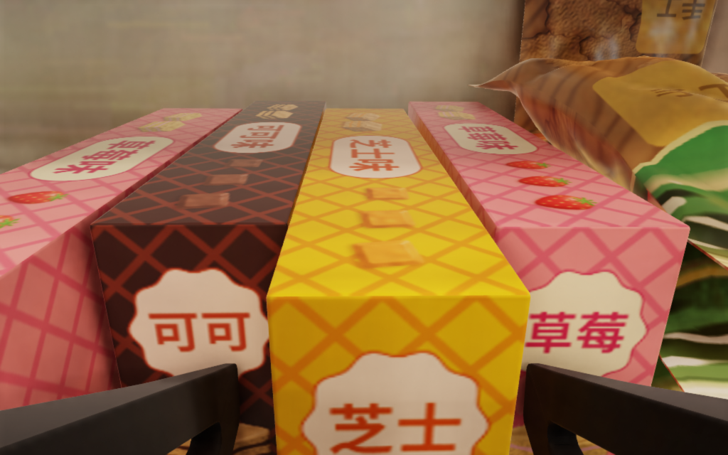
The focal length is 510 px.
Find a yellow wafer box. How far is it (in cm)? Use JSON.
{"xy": [364, 249], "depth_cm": 9.1}
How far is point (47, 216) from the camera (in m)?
0.106
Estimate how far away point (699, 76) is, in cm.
17.0
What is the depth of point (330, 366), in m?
0.080
